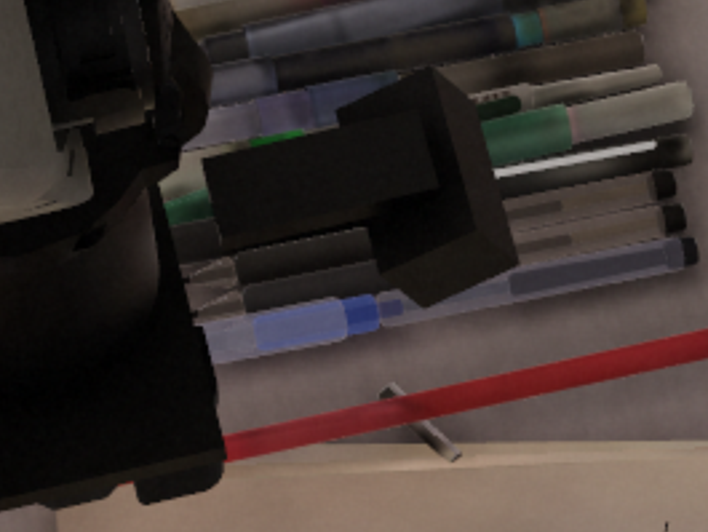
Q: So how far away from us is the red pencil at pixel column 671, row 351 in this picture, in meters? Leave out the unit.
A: 1.54
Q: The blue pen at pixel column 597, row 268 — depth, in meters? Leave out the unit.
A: 1.58
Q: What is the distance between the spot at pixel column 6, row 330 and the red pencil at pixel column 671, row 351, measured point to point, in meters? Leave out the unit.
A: 0.20
